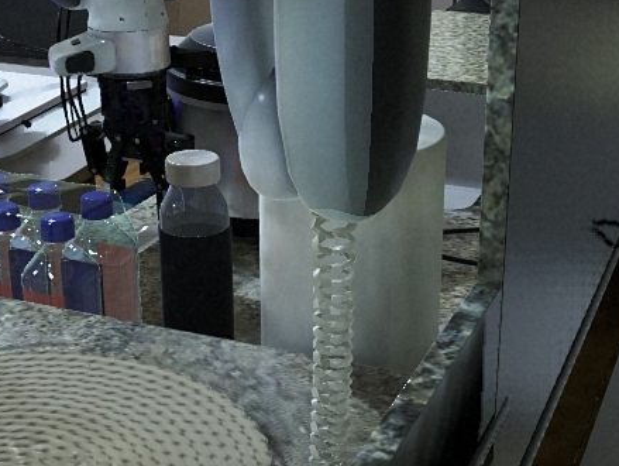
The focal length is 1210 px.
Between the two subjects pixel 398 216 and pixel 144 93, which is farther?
pixel 144 93

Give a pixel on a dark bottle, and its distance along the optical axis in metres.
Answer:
(207, 239), 1.111 metres

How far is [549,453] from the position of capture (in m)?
1.49

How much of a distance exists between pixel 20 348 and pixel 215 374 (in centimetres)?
17.0

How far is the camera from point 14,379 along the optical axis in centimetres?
94.7

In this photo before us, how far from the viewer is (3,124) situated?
1.92 meters

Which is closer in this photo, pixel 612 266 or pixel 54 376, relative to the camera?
pixel 54 376

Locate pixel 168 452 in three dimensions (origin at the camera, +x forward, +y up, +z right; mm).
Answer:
(849, -153, -98)

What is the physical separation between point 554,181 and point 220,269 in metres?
0.32

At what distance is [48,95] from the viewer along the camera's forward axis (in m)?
2.06

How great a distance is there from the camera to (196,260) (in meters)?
1.12

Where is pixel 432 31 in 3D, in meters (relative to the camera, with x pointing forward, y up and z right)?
(2.657, 0.446, 0.272)

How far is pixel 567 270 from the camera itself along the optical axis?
1.16 m

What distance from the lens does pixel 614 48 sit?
125.5 centimetres

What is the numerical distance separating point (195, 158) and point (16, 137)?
87.6 centimetres

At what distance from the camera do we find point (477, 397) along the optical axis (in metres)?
0.85

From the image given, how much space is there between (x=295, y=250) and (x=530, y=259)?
0.19 metres

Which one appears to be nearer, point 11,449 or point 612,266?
point 11,449
